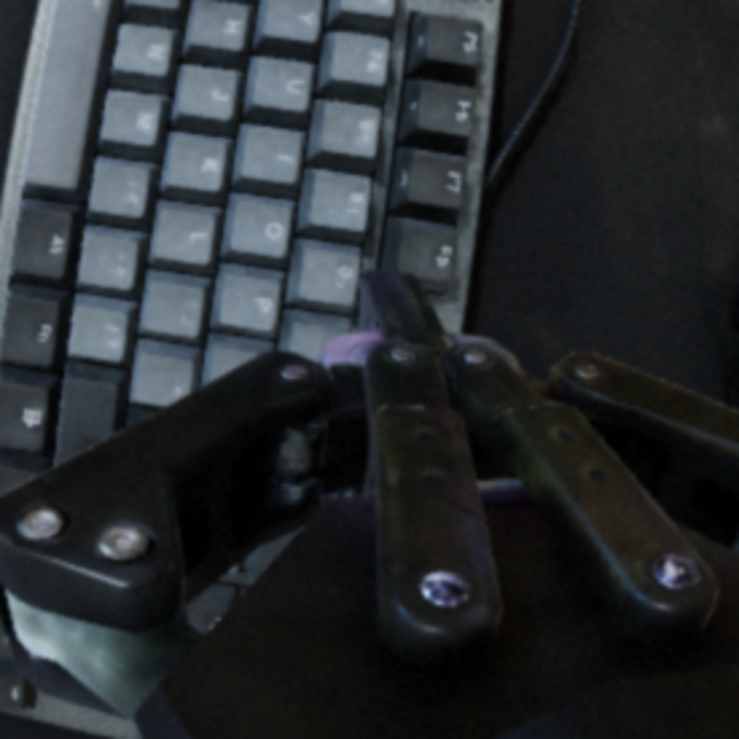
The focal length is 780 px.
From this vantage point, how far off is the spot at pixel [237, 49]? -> 189 millimeters
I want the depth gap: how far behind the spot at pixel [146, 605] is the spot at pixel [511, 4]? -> 150 millimeters
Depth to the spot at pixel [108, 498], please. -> 87 millimeters
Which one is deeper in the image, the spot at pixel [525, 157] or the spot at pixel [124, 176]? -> the spot at pixel [525, 157]
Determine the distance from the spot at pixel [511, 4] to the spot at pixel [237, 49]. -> 97 millimeters
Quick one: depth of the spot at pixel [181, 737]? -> 64 millimeters
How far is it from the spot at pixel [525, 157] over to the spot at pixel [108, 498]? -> 188 millimeters
